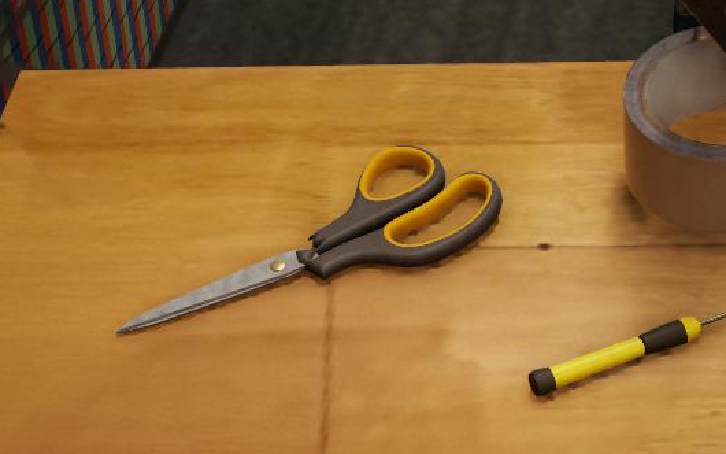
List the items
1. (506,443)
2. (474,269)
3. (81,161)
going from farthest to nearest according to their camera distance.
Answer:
(81,161) > (474,269) > (506,443)

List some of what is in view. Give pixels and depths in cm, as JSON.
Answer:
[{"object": "small yellow screwdriver", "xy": [629, 351], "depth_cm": 109.3}, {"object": "scissors", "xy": [355, 227], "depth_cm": 116.7}]

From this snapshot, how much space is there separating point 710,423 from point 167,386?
24.6 centimetres

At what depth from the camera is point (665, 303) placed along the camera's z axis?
44.37 inches

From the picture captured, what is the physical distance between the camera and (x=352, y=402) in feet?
3.586

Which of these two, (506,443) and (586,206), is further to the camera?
(586,206)

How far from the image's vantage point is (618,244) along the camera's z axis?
1159mm

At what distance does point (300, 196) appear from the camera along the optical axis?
1.200 meters

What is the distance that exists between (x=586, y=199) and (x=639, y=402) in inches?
5.46

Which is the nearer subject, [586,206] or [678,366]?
[678,366]

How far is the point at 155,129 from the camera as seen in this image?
4.092 ft

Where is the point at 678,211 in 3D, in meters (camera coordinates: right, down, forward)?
(0.148, -0.007, 1.135)

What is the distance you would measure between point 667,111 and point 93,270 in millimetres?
289

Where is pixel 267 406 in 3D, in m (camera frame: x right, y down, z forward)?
(-0.043, 0.081, 1.095)

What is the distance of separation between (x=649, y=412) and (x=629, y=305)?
0.226 feet

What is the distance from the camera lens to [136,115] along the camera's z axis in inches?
49.48

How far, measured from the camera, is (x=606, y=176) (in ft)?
3.926

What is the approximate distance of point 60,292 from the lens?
1160mm
